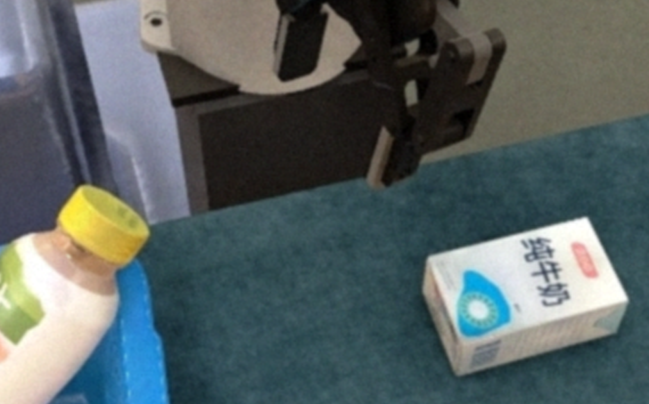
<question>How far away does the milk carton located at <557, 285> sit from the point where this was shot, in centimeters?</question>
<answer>About 71.5 centimetres.</answer>
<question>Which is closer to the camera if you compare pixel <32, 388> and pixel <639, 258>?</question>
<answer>Pixel <32, 388>.</answer>
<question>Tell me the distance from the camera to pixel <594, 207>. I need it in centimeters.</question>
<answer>About 80.1 centimetres.</answer>
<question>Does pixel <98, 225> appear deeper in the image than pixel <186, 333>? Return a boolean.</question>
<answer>False</answer>
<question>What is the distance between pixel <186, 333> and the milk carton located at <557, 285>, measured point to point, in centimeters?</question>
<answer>About 22.6 centimetres.</answer>
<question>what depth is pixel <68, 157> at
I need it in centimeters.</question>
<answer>About 91.9 centimetres.</answer>
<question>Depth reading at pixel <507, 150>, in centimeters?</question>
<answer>About 82.8 centimetres.</answer>
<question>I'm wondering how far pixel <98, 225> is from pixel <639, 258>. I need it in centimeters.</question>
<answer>About 36.6 centimetres.</answer>
